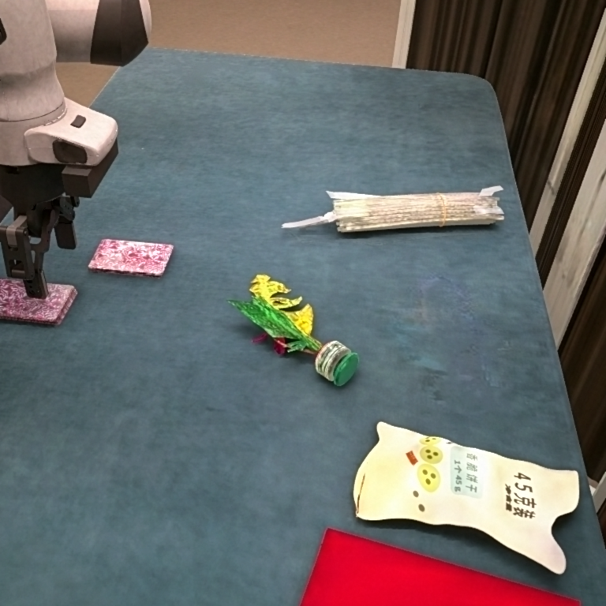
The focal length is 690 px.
The camera depth at the point at <284, 297> is 0.82m.
Along the depth axis, the point at <345, 385> lies beyond the cream snack bag located at <450, 489> by 0.13m.
The point at <28, 282> and the cream snack bag located at <450, 489> are 0.48m apart.
The depth of the point at <28, 282> is 0.73m.
The distance from the camera to the point at <52, 195> is 0.69m.
